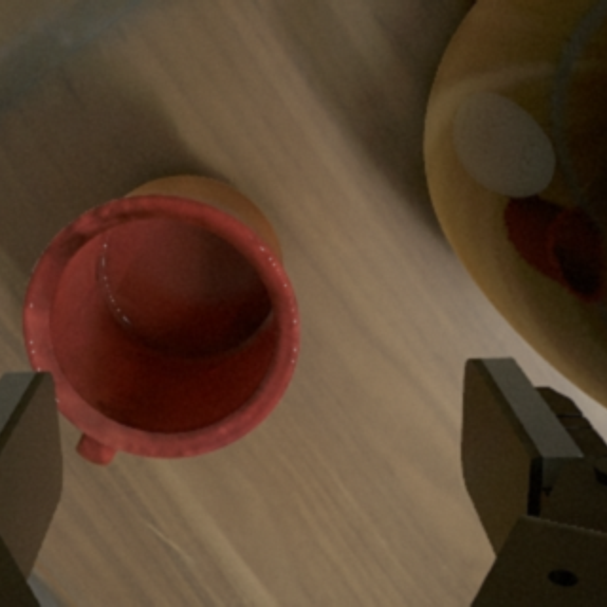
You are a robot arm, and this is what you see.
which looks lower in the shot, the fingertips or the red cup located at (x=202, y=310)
In the shot, the fingertips appear lower than the red cup located at (x=202, y=310).

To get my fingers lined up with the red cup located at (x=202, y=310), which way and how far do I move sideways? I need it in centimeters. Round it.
For the red cup located at (x=202, y=310): 2 cm to the left.

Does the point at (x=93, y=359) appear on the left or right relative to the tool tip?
I'd say left.

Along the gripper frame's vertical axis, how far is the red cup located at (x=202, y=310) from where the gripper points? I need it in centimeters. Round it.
For the arm to point straight at the red cup located at (x=202, y=310), its up/down shift in the gripper's frame is 6 cm down.

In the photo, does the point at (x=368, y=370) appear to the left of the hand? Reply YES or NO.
NO

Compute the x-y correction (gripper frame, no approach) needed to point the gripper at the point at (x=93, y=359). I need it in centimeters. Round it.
In the end effector's frame, pointing the fingers straight at the point at (x=93, y=359) calls for a shift of 6 cm to the left and 6 cm down.

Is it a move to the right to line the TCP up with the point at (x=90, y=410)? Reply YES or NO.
NO

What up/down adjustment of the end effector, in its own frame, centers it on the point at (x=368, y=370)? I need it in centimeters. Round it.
The gripper's vertical error to the point at (x=368, y=370), expressed in its own frame, is 9 cm down.

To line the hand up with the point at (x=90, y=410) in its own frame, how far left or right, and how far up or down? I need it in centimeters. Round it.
Aligning the claw with the point at (x=90, y=410) in the tool frame takes 6 cm to the left and 7 cm down.

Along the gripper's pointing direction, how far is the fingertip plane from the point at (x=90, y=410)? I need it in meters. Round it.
0.17 m along the approach axis.

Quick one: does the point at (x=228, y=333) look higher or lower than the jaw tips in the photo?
The point at (x=228, y=333) is higher in the photo.

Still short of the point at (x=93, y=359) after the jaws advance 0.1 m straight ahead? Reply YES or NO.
YES

